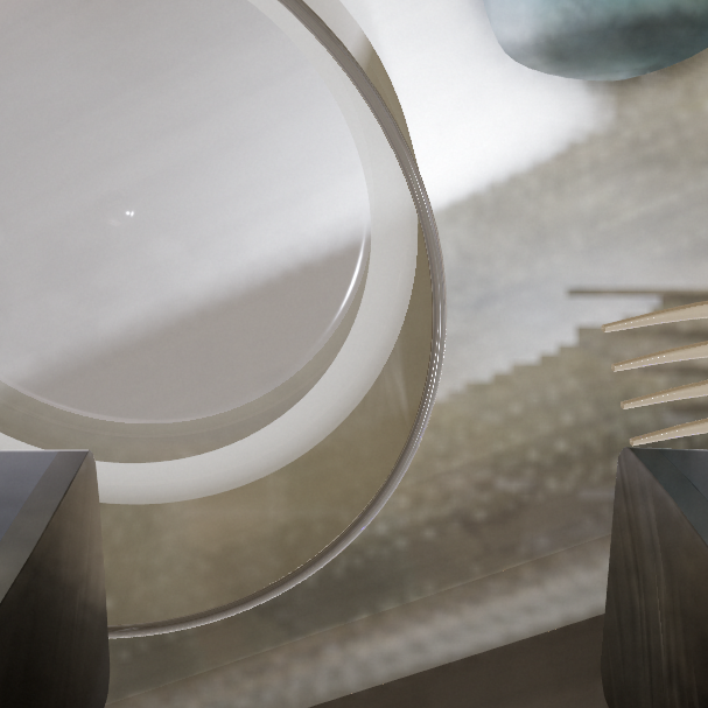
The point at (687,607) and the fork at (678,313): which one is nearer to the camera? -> The point at (687,607)
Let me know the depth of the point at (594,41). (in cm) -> 14 centimeters
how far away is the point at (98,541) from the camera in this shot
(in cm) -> 7 centimeters
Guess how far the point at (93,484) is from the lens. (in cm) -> 7 centimeters
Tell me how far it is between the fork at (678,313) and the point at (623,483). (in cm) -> 9 centimeters
